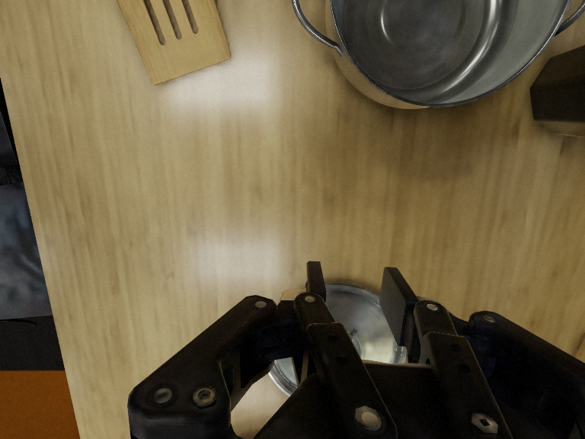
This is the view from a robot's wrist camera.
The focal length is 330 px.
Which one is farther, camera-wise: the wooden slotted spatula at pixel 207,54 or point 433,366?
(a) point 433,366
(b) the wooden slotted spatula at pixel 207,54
b
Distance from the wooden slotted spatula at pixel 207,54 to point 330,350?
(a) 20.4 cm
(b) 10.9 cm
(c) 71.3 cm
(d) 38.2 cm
a
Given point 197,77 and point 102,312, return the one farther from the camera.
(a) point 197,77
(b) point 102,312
b
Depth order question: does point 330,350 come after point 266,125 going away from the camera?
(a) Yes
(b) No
b
